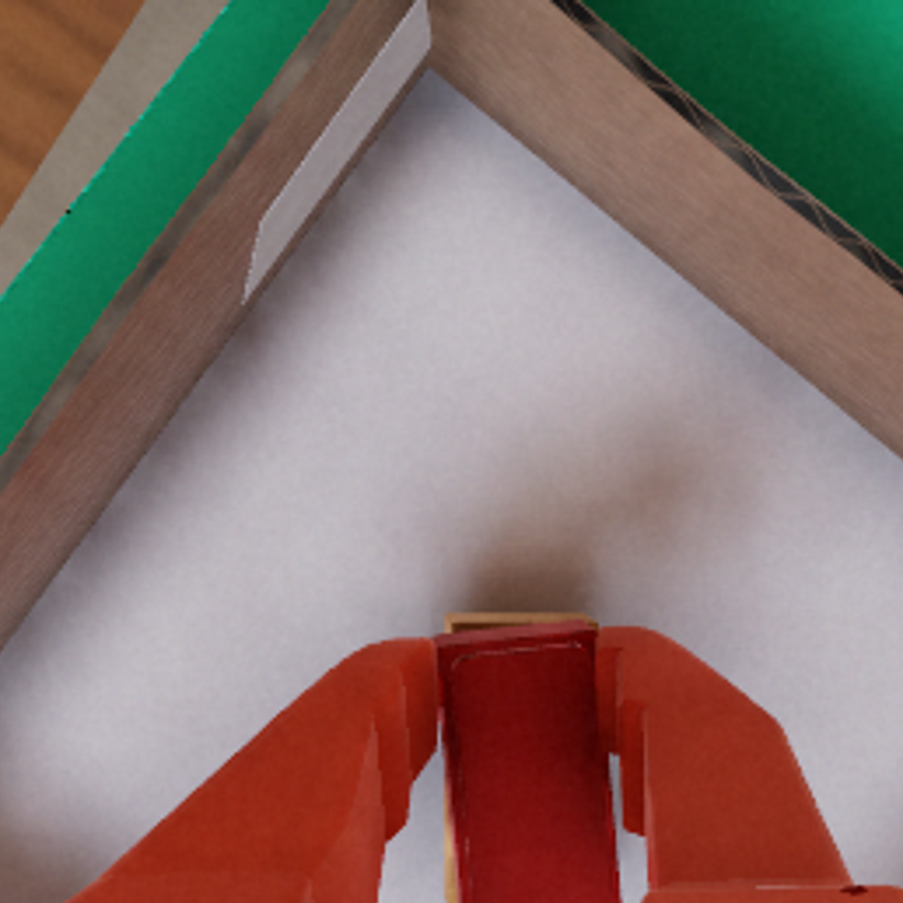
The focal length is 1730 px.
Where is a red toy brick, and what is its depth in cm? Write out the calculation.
Pixel: (516, 824)
Opposite edges: (448, 798), (612, 782)
Apparent size = √((612 - 448)² + (798 - 782)²) = 165 px
True size ≈ 1.6 cm
Distance = focal length × true size / apparent size = 1730 × 1.6 / 165 = 16.8 cm
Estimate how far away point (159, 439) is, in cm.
18.4
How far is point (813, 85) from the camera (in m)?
0.197
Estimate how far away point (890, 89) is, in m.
0.198
